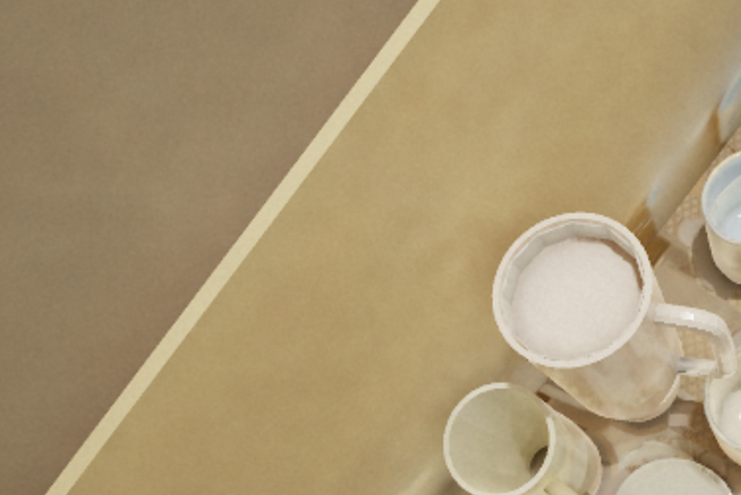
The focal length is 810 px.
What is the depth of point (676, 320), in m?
0.487
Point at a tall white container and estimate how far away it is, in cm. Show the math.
Position in the image: (556, 284)
Opposite edges: (521, 343), (624, 239)
Span in pixels = √((624 - 521)² + (343 - 239)²) = 146 px
True span ≈ 9.0 cm
Distance from the camera = focal length · true span / span in pixels = 810 · 9.0 / 146 = 49.9 cm
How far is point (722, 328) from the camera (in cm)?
49.0
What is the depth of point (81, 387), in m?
0.360
